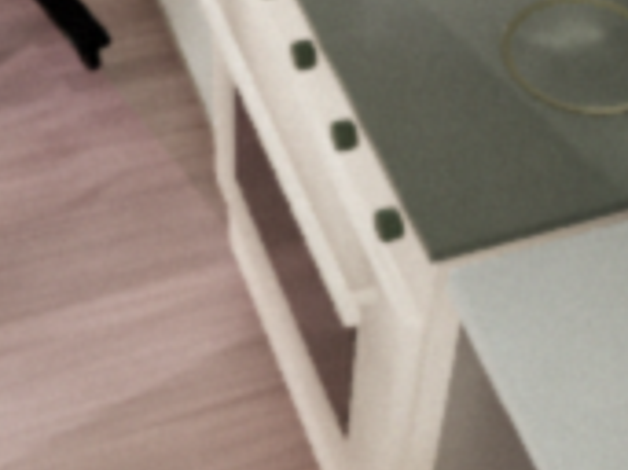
measured distance the spot at pixel (134, 86) to the spot at pixel (145, 100) (m): 0.05
the spot at pixel (431, 416) camera depth (m): 1.72
the spot at pixel (258, 358) to the spot at pixel (501, 38) straight line (m): 0.98
